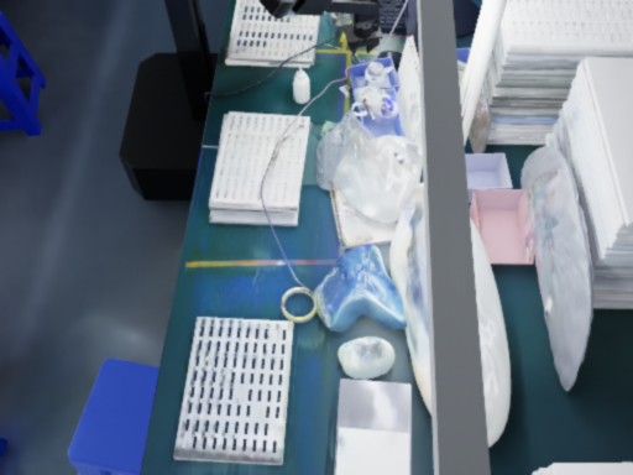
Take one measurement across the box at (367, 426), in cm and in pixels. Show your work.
Actual span ≈ 15.2 cm
Edges: (336, 426), (411, 426)
Apparent span = 411 − 336 = 75 px
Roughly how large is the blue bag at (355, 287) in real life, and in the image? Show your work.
Actual span ≈ 18.9 cm
Edges: (315, 289), (395, 286)
Apparent span = √((395 − 315)² + (289 − 286)²) = 80 px
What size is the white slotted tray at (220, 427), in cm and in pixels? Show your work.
Actual span ≈ 31.8 cm
Edges: (228, 462), (239, 319)
Apparent span = √((239 − 228)² + (462 − 319)²) = 143 px
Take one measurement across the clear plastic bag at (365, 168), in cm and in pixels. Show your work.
Actual span ≈ 20.5 cm
Edges: (347, 201), (385, 134)
Apparent span = √((385 − 347)² + (201 − 134)²) = 77 px
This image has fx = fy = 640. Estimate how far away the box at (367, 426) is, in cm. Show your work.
Distance = focal length × actual span / apparent span = 640 × 15.2 / 75 = 129.7 cm
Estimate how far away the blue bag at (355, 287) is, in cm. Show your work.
Distance = focal length × actual span / apparent span = 640 × 18.9 / 80 = 151.2 cm
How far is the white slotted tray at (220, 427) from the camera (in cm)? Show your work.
Distance = focal length × actual span / apparent span = 640 × 31.8 / 143 = 142.3 cm
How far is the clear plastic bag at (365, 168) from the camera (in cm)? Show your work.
Distance = focal length × actual span / apparent span = 640 × 20.5 / 77 = 170.4 cm
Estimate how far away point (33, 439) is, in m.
2.100
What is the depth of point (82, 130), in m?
2.788
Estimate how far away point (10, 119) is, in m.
2.702
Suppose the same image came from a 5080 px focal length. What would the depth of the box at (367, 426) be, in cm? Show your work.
Distance = focal length × actual span / apparent span = 5080 × 15.2 / 75 = 1029.5 cm
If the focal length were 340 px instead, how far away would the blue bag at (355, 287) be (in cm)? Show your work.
Distance = focal length × actual span / apparent span = 340 × 18.9 / 80 = 80.3 cm
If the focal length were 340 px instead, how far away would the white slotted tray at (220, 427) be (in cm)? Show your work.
Distance = focal length × actual span / apparent span = 340 × 31.8 / 143 = 75.6 cm
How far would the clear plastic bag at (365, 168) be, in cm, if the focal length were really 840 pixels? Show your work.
Distance = focal length × actual span / apparent span = 840 × 20.5 / 77 = 223.6 cm
